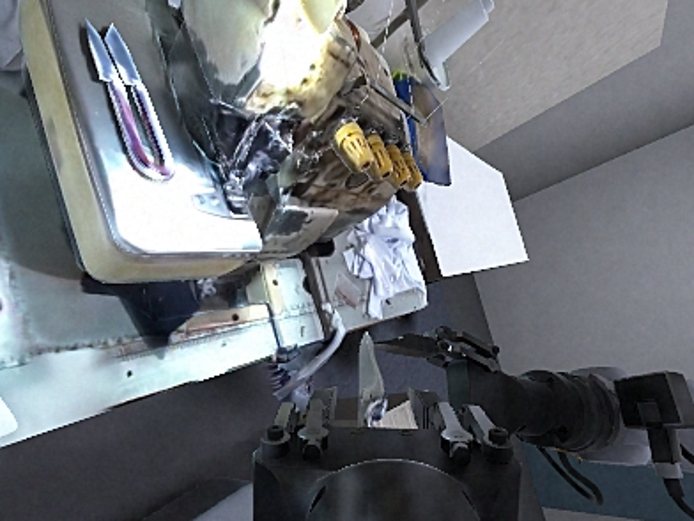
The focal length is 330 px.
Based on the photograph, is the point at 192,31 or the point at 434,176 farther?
the point at 434,176

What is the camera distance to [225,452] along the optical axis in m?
0.91

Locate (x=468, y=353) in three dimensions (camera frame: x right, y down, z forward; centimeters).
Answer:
(9.4, 7.6, 23.9)

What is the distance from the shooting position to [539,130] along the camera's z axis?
1540mm

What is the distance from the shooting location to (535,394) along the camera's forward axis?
24.6cm

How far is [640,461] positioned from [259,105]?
0.44 metres

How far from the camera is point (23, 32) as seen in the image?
0.28 meters

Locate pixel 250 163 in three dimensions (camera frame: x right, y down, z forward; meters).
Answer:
(-0.072, -0.065, 0.276)

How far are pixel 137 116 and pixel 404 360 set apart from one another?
5.564 feet

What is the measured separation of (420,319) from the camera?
6.565 feet

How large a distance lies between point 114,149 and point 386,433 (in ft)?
0.78

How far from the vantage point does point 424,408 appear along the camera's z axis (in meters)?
0.16

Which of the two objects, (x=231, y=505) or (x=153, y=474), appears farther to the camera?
(x=153, y=474)

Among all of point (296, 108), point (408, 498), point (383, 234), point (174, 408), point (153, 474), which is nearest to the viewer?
point (408, 498)

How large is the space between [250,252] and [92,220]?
0.333 ft

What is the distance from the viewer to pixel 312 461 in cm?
9.9

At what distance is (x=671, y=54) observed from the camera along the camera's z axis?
125.3cm
